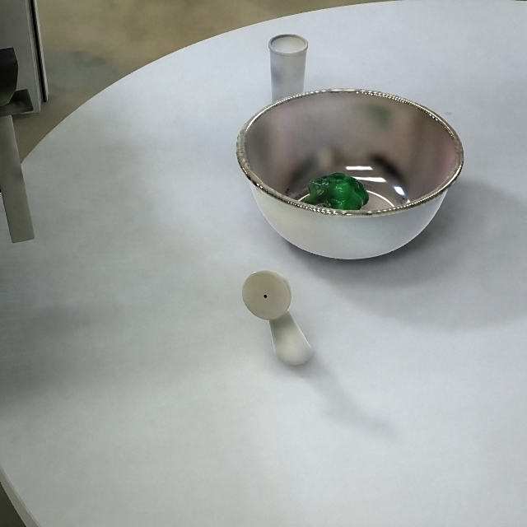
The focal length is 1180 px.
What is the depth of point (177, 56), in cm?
122.0
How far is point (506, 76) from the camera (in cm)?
118.9
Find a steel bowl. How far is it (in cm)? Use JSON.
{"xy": [351, 140], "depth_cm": 104.1}
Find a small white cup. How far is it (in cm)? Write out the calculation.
Pixel: (285, 78)
Edge pixels: (270, 68), (305, 66)
Size in the image = sqrt((305 - 270)^2 + (68 - 66)^2) = 35 px
Real size: about 3.2 cm
Depth = focal length * real size / size in the image = 1180 * 3.2 / 35 = 107.9 cm
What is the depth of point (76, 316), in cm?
90.6
